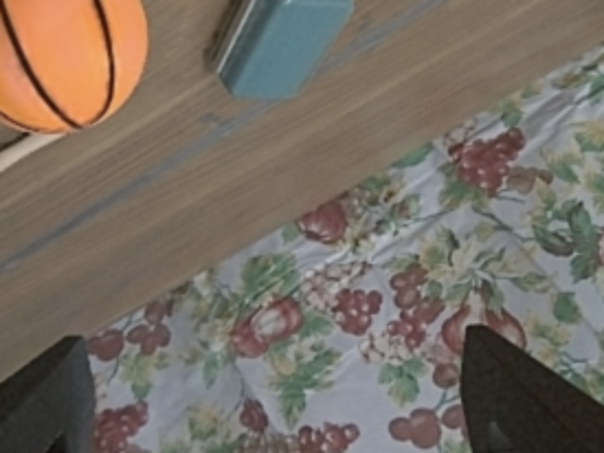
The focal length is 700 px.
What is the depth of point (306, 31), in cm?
53.2
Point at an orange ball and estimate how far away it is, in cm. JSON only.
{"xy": [31, 36], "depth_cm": 36.6}
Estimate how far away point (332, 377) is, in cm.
82.5
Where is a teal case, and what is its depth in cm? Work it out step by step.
Pixel: (286, 53)
Opposite edges: (233, 6), (327, 53)
Size in pixels = sqrt((327 - 233)^2 + (53 - 6)^2) = 105 px
Physical size ≈ 8.4 cm
Depth = focal length * physical size / size in pixels = 700 * 8.4 / 105 = 56.0 cm
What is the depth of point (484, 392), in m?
0.10
